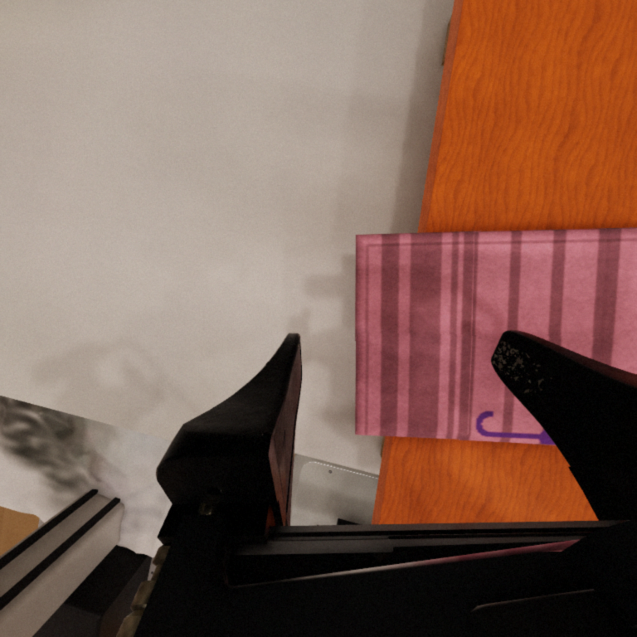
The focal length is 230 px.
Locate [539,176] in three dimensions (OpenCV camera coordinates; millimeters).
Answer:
(145, -93, 151)

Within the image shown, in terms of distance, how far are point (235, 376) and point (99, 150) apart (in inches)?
12.41

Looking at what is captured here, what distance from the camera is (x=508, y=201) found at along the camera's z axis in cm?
15.4

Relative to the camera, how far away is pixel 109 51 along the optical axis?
0.268 meters

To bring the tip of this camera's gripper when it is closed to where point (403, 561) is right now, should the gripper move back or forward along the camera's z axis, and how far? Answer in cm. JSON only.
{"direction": "back", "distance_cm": 7.6}

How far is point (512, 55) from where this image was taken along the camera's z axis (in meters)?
0.148

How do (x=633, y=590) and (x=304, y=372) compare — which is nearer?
(x=633, y=590)

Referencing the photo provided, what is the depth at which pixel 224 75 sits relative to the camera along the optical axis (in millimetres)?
259

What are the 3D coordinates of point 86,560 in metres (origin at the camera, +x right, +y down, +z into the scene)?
(-0.533, 0.556, 0.531)

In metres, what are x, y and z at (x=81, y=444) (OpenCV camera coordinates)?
(-0.648, 0.346, 0.633)

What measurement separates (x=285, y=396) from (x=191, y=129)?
13.38 inches

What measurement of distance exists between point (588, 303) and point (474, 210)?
92mm

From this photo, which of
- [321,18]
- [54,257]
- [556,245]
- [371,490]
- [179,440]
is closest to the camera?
[179,440]

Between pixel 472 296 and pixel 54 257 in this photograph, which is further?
pixel 54 257

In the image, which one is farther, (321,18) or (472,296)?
(321,18)

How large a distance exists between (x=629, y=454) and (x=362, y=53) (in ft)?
1.220

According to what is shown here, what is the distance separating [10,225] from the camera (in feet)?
0.956

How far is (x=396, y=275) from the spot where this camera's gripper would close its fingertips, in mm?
56

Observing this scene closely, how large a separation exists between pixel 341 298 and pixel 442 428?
0.513ft

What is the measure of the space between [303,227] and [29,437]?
97.7 centimetres

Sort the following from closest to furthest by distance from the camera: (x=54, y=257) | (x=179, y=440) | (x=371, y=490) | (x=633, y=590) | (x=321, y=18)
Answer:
(x=633, y=590)
(x=179, y=440)
(x=321, y=18)
(x=54, y=257)
(x=371, y=490)

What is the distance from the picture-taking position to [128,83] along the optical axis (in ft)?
0.880

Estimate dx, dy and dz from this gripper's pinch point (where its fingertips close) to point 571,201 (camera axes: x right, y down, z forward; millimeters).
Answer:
(123, -91, 32)

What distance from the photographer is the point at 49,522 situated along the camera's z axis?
52.8 centimetres

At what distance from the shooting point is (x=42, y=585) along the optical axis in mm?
442

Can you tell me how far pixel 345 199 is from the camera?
25.7 centimetres

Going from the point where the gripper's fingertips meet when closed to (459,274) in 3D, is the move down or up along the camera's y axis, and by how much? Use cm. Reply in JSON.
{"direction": "up", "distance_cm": 4.3}
